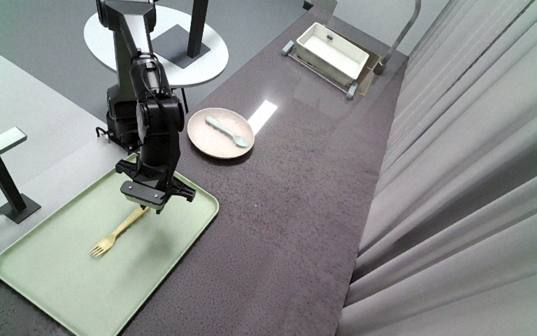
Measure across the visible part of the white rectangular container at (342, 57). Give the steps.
Actual span ≈ 31.2 cm
Edges: (301, 35), (357, 76)
Span in pixels = √((357 − 301)² + (76 − 35)²) = 69 px
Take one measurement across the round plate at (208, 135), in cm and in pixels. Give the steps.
Actual span ≈ 19.3 cm
Edges: (188, 133), (253, 133)
Span in pixels = 253 − 188 = 65 px
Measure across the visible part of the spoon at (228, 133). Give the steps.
Actual span ≈ 15.6 cm
Edges: (204, 118), (248, 146)
Span in pixels = √((248 − 204)² + (146 − 118)²) = 52 px
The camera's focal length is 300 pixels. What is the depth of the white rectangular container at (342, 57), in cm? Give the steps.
Depth = focal length × actual span ÷ span in pixels = 300 × 31.2 ÷ 69 = 135.7 cm
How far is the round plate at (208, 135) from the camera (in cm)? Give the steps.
Depth = focal length × actual span ÷ span in pixels = 300 × 19.3 ÷ 65 = 89.1 cm
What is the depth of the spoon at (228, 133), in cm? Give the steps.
Depth = focal length × actual span ÷ span in pixels = 300 × 15.6 ÷ 52 = 90.0 cm
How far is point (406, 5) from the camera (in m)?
1.571
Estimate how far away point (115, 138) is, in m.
0.876
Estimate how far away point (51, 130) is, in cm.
86.1
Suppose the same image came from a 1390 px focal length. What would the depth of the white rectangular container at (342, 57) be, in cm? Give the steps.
Depth = focal length × actual span ÷ span in pixels = 1390 × 31.2 ÷ 69 = 628.5 cm
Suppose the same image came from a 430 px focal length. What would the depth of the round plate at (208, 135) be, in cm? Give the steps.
Depth = focal length × actual span ÷ span in pixels = 430 × 19.3 ÷ 65 = 127.7 cm
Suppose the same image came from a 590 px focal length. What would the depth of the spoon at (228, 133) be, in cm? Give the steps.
Depth = focal length × actual span ÷ span in pixels = 590 × 15.6 ÷ 52 = 177.0 cm
